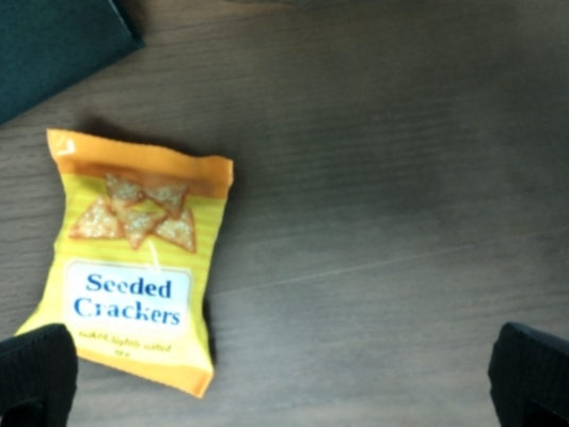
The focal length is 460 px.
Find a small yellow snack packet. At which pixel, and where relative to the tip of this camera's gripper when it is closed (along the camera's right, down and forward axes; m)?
(122, 208), offset (-0.052, -0.028, 0.058)

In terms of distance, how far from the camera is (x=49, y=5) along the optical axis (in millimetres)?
138

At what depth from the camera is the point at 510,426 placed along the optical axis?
0.083 m

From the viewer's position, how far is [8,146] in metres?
0.176

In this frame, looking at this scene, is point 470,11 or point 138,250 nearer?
point 138,250

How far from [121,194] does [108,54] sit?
0.061 metres

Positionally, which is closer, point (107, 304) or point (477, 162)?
point (107, 304)

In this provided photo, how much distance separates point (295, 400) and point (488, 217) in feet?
0.324

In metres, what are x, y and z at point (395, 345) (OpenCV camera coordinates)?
(0.040, 0.048, 0.168)

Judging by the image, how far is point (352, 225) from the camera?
0.570ft

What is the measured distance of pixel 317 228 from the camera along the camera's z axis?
173 millimetres

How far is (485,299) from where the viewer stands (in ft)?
0.560

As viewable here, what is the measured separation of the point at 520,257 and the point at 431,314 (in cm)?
3.9

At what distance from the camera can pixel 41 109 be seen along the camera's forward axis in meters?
0.178

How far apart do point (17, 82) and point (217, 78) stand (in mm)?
71

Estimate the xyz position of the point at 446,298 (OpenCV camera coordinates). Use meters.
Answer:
(0.060, 0.031, 0.171)

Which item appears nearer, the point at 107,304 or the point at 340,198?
the point at 107,304

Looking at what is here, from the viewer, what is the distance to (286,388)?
0.166 metres
